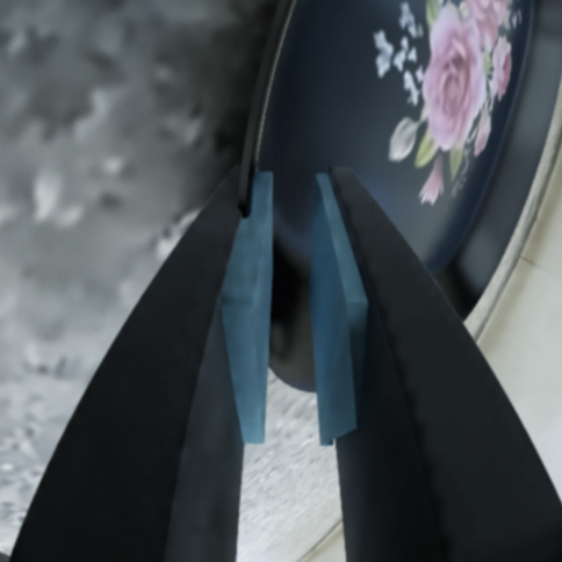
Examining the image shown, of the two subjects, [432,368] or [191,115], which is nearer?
[432,368]

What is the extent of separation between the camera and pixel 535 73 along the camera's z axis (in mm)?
145

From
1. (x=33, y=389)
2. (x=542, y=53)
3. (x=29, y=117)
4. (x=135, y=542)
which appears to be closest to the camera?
(x=135, y=542)

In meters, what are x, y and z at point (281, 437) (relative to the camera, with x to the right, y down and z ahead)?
(0.000, 0.076, 0.152)

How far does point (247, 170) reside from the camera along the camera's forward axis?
0.040 meters

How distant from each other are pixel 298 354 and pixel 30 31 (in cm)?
8.4

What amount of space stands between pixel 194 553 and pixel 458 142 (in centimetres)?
15.5

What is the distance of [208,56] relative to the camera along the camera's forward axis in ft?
0.172

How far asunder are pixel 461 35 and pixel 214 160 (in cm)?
11.0

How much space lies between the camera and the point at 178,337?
0.024 meters

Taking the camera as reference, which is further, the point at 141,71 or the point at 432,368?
the point at 141,71

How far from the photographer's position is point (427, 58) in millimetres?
86

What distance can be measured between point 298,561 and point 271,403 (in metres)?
0.803

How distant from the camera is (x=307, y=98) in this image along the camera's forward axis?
67 mm

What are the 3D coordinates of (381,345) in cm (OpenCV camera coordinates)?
(0.8, 0.5, 2.6)

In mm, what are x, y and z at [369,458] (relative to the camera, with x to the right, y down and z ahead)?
(8, 16, 27)

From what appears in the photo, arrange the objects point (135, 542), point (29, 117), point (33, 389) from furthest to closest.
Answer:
1. point (33, 389)
2. point (29, 117)
3. point (135, 542)

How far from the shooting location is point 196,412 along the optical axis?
2.1cm

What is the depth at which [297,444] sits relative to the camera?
0.170 m

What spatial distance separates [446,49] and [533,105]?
0.410 feet

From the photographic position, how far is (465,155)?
5.24 inches

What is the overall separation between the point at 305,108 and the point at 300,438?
0.158 meters
